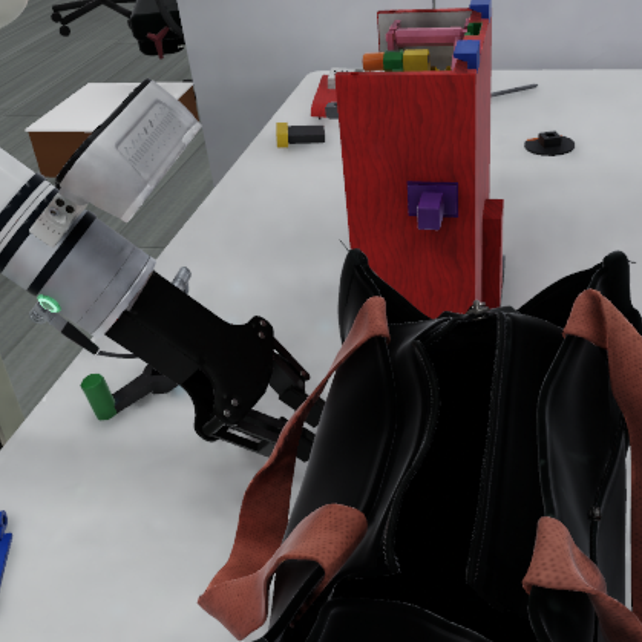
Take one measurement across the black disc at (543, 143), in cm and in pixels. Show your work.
Real span ≈ 5.6 cm
Endpoints: (524, 143), (574, 143)
Apparent span = 574 - 524 = 50 px
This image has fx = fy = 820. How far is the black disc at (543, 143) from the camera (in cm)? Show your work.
Distance = focal length * real span / apparent span = 820 * 5.6 / 50 = 91.8 cm
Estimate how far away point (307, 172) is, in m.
0.93
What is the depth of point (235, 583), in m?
0.33
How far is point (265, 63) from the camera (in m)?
1.29
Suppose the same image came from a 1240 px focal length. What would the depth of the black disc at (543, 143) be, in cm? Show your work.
Distance = focal length * real span / apparent span = 1240 * 5.6 / 50 = 138.9 cm
